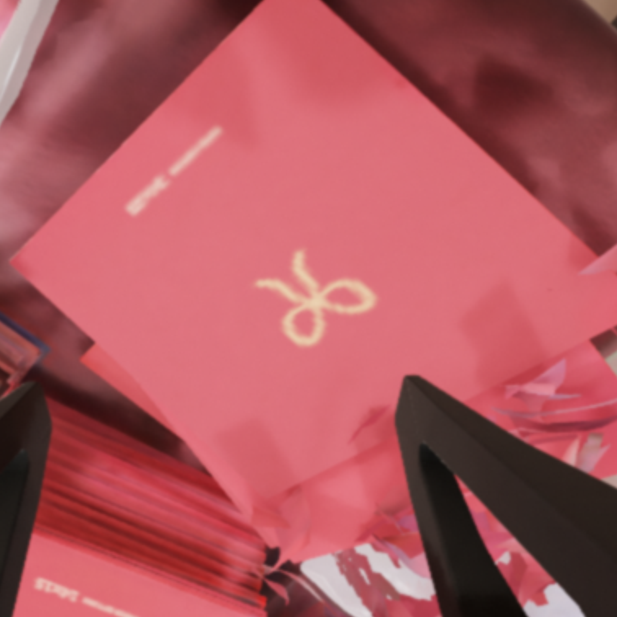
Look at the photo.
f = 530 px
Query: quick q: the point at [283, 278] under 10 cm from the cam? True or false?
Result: false
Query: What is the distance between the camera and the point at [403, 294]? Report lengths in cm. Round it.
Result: I'd say 18 cm.
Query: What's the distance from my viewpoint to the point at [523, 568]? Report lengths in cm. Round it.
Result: About 22 cm from the camera.
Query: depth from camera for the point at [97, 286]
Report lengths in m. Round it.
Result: 0.18 m or so.
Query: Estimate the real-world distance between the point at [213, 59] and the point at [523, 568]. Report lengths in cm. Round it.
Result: About 22 cm.
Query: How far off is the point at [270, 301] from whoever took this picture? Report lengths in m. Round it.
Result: That's 0.18 m.
